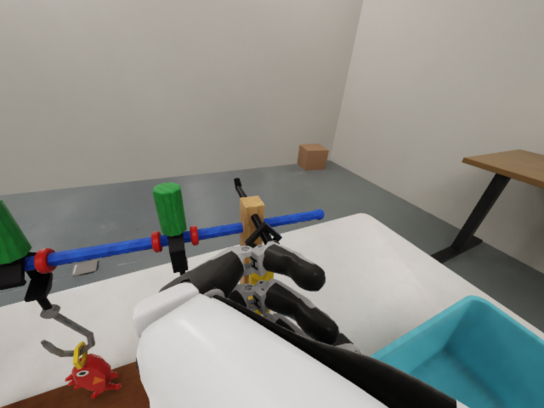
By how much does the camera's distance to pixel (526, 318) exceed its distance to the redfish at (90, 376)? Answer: Roughly 964 mm.
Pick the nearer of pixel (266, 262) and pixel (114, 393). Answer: Pixel (266, 262).
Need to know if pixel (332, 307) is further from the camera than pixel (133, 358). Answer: Yes.
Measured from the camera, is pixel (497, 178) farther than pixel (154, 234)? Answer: Yes.
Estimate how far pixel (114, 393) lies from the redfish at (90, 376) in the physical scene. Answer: Roughly 63 mm.
